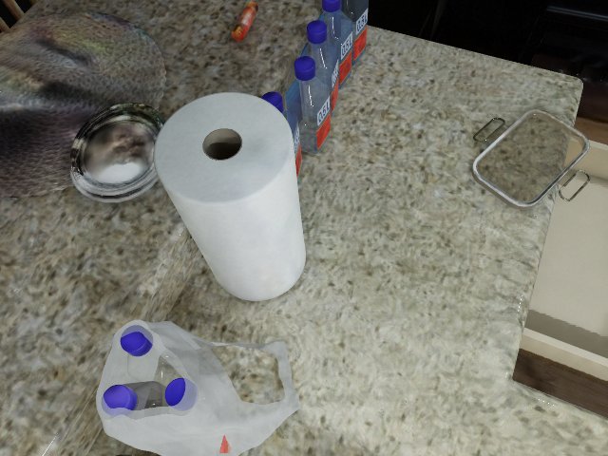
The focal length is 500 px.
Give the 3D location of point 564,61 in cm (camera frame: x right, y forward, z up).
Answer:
(106.4, 204.2, 68.0)

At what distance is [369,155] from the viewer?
85.0 cm

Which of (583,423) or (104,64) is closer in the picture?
(583,423)

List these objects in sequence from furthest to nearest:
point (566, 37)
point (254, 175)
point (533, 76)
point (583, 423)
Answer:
point (566, 37)
point (533, 76)
point (583, 423)
point (254, 175)

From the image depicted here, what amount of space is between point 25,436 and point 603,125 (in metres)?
2.05

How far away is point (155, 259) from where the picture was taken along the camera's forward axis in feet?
2.14

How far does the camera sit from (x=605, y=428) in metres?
0.63

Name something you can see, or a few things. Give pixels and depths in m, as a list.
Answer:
- white paper towel roll [239,233]: 0.546 m
- water bottle [313,131]: 0.796 m
- translucent plastic bag [215,403]: 0.548 m
- clear lid [534,130]: 0.839 m

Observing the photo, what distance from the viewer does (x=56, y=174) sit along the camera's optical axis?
0.72 m

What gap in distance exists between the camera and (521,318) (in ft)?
2.32

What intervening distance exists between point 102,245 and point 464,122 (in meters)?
0.62

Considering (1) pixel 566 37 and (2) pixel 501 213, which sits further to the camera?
(1) pixel 566 37

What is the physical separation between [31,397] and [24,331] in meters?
0.09

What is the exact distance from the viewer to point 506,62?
927 millimetres

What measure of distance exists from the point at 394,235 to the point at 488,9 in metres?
1.69

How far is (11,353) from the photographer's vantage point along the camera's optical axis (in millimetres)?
605

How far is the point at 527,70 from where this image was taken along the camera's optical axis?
3.001 ft

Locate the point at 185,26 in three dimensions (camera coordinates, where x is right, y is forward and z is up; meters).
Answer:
(-0.202, 0.855, 0.345)
